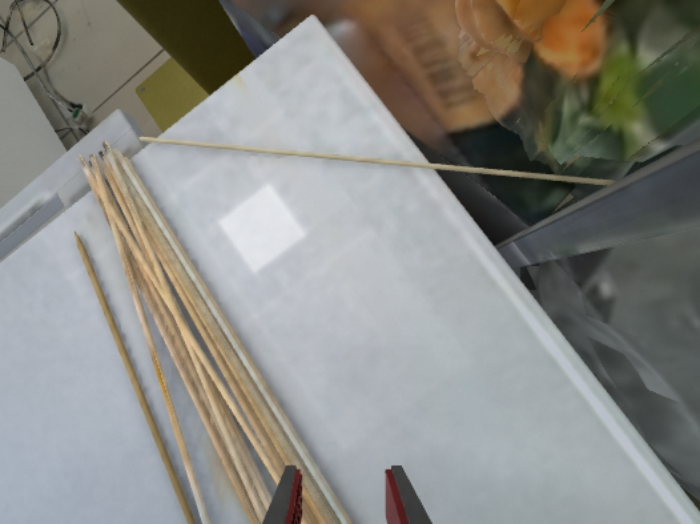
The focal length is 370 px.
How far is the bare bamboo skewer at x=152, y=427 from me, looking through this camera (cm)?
23.5 centimetres
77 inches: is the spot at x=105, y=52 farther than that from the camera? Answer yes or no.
no
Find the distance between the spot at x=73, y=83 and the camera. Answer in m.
1.321 metres
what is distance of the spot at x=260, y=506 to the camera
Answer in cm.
21.8 centimetres
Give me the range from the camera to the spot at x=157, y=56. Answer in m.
1.283 metres
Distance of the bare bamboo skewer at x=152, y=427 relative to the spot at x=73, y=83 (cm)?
160.3 centimetres
